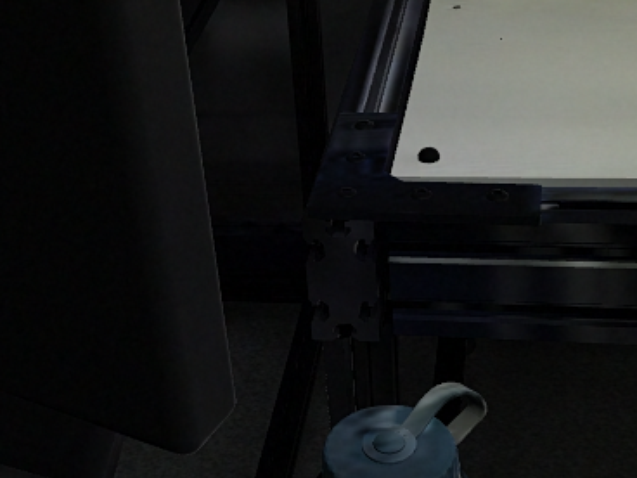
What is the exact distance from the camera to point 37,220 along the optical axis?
0.32m

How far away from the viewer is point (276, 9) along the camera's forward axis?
2.13 m

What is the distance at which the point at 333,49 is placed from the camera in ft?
7.07

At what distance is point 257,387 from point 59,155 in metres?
1.85

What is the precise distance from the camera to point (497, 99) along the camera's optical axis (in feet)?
2.68

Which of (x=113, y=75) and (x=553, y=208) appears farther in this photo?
(x=553, y=208)

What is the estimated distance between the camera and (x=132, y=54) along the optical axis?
0.28 meters

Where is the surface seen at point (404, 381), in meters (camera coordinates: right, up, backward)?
(0.154, -0.257, -2.112)

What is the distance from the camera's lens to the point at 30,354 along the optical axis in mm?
357

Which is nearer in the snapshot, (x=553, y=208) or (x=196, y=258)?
(x=196, y=258)

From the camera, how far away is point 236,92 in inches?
87.86

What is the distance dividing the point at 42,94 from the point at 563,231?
453mm

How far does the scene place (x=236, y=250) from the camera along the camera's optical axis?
93.56 inches

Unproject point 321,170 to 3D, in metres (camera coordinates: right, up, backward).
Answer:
(0.001, 0.043, -0.748)

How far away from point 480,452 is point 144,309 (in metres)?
1.69

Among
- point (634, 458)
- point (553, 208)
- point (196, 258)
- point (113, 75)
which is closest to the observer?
point (113, 75)

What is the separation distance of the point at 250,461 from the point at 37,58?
1.72m

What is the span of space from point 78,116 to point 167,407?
3.63 inches

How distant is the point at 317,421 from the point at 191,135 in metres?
1.76

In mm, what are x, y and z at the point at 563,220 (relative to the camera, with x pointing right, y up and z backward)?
(142, 10, -693)

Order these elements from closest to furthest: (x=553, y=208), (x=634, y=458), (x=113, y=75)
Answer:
(x=113, y=75) < (x=553, y=208) < (x=634, y=458)

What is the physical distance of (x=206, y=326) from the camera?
13.25 inches
